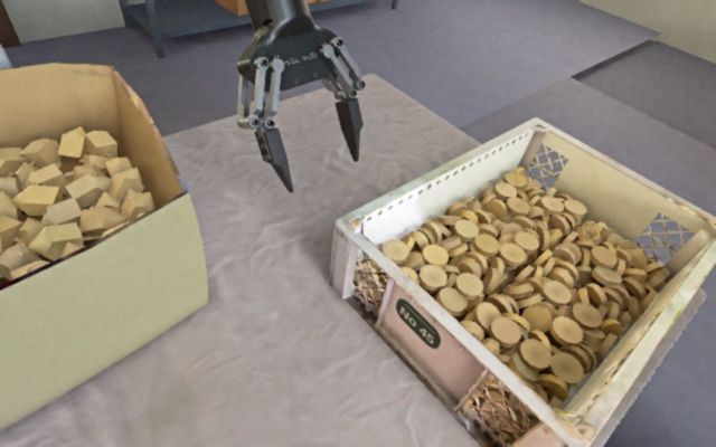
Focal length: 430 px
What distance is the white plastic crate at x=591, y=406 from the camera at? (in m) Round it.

The camera is separated from the white plastic crate at x=591, y=406 by 0.39m.

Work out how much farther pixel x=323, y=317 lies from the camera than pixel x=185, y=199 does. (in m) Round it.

Compared with pixel x=185, y=199, pixel x=323, y=317 is farther from the lens by 0.14m.

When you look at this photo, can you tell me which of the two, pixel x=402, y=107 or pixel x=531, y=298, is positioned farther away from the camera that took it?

Of pixel x=402, y=107 and pixel x=531, y=298, the one sitting further away is pixel x=402, y=107.

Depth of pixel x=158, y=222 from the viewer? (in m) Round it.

From the lens, pixel x=158, y=222 is about 0.41m away.

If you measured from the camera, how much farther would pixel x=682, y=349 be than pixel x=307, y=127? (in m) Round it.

Pixel x=682, y=349 is more remote from the camera than pixel x=307, y=127 by 0.67m.

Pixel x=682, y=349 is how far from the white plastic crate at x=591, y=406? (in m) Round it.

The Euclidean distance from the white plastic crate at x=591, y=406 to pixel x=682, y=349 measures 1.53m.

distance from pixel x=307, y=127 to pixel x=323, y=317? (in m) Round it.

The distance from pixel x=307, y=127 to pixel x=323, y=317 is 0.45m.

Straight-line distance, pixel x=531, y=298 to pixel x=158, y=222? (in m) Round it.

The distance separating pixel x=531, y=298 and pixel x=158, y=222 is roughly 0.46m.

